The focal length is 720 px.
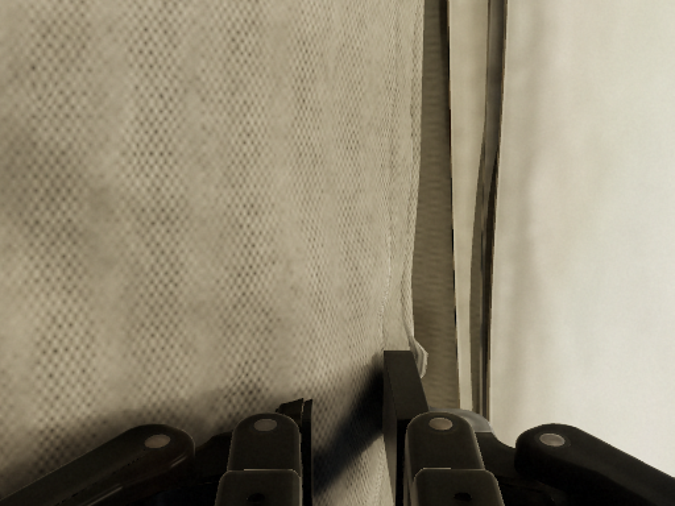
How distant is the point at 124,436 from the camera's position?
0.125 m

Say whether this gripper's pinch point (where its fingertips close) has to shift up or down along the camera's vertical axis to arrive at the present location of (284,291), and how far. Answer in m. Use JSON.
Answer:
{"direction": "up", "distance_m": 0.026}

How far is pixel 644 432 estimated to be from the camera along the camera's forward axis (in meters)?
0.310

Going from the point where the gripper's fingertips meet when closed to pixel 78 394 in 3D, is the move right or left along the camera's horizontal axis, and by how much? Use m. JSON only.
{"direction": "left", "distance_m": 0.047}

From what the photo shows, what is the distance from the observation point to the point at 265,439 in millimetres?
124

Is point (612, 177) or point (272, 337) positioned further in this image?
point (612, 177)

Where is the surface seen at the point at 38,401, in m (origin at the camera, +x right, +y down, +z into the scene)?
(-0.050, 0.025, 0.120)

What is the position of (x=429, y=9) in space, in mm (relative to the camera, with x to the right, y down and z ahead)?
(35, -92, 273)

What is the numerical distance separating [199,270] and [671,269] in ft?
0.751

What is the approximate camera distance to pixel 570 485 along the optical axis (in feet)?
0.380

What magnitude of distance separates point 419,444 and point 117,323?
0.185ft

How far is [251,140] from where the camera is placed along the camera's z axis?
0.445ft

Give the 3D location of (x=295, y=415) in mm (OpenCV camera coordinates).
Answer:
(-8, 31, 138)

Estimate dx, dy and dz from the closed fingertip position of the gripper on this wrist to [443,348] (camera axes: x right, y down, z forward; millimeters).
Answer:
(42, 7, 127)

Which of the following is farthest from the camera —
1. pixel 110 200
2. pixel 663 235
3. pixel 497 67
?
pixel 663 235

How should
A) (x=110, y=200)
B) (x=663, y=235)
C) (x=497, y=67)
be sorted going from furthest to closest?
(x=663, y=235) > (x=497, y=67) > (x=110, y=200)

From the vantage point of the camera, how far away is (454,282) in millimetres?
291

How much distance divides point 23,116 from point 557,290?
21.2 centimetres

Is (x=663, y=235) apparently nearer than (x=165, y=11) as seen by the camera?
No

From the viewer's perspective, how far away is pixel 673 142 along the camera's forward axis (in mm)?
275

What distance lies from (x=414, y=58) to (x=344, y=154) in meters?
0.046

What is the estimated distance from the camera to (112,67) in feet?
0.397

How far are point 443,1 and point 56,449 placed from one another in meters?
0.213

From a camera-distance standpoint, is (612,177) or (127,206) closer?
(127,206)

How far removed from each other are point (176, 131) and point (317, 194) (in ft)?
0.116

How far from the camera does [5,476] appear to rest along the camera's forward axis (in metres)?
0.122

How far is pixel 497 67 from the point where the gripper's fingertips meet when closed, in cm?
14.5
